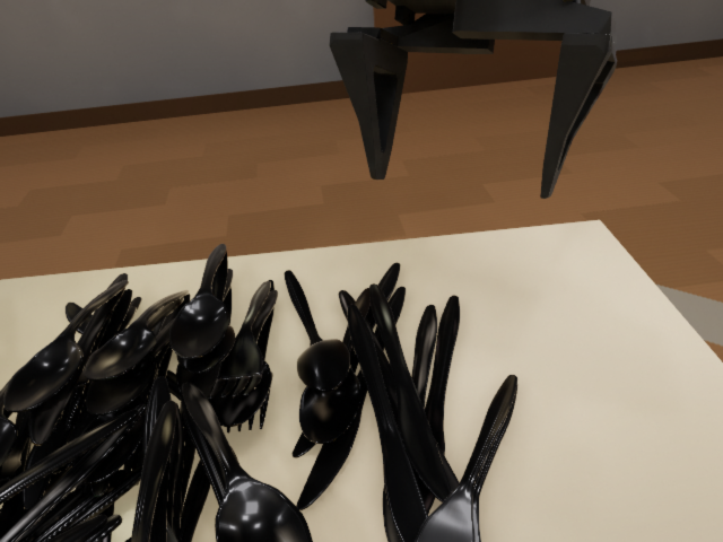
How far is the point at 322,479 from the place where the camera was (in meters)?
0.294

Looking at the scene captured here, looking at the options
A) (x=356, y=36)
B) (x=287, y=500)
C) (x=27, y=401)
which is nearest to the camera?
(x=287, y=500)

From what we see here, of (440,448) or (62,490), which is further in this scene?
(440,448)

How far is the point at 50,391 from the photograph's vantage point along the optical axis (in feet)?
0.967

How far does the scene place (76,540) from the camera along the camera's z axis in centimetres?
22.8

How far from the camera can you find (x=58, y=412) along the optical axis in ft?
0.934

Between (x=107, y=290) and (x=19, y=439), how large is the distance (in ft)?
0.334

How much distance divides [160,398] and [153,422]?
1.5 centimetres

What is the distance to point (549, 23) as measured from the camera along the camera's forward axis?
28.4 cm

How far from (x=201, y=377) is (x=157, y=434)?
0.084 m

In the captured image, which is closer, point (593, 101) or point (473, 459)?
point (473, 459)

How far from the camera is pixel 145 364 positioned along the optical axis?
1.063ft

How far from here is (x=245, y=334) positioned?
13.71 inches

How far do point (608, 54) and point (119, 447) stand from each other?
280 millimetres

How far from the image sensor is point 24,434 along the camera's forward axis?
0.316 meters

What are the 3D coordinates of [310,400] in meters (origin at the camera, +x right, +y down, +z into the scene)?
(-0.027, 0.067, 0.332)

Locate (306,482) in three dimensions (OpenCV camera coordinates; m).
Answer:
(-0.025, 0.098, 0.295)
